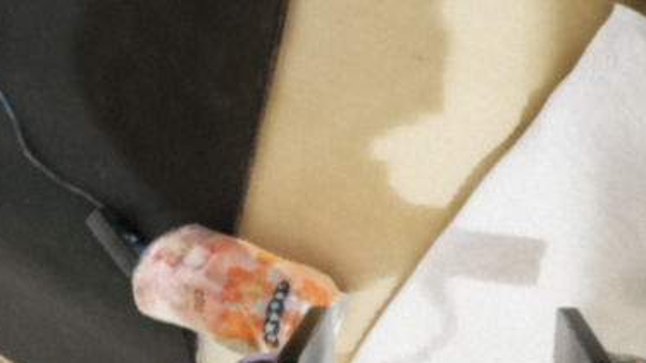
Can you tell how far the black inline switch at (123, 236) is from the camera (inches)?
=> It's 15 in away.
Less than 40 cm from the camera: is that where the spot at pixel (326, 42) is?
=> Yes
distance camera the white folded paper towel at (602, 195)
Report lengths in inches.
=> The camera is 7 in from the white folded paper towel at (602, 195).
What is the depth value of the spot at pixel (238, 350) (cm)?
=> Around 31 cm.
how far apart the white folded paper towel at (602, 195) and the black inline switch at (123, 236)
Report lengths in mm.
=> 328 mm
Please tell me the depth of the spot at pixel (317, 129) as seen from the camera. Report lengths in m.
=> 0.28 m, roughly.
